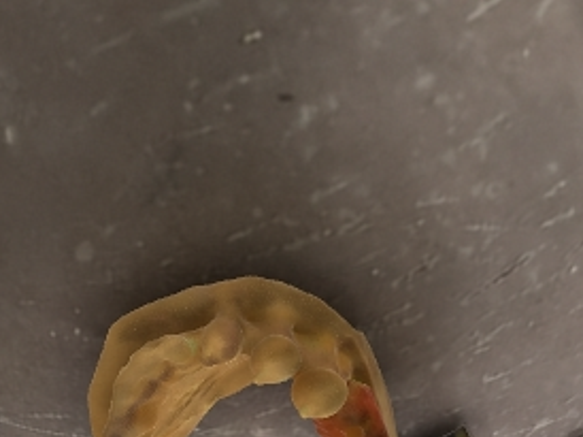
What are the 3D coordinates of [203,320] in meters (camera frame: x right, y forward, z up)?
(-0.013, 0.092, -0.016)

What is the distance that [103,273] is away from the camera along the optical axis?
0.328 ft

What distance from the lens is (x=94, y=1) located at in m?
0.083

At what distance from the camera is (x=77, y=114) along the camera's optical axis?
0.294ft

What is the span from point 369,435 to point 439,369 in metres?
0.027

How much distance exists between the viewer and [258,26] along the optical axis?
0.287 ft

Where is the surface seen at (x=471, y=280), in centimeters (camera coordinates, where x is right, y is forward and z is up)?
(3.3, 10.7, -1.1)

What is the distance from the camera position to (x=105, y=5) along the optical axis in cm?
8.4

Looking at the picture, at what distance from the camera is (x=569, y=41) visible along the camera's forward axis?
92 mm

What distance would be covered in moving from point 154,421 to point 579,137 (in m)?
0.085

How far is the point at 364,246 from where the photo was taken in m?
0.102

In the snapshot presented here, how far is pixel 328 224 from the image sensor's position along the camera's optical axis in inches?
3.95

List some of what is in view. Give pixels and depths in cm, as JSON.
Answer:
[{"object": "yellow dental cast", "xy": [215, 348], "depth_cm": 8.1}]

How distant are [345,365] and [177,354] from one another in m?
0.030

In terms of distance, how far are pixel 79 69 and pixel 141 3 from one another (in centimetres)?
1.4
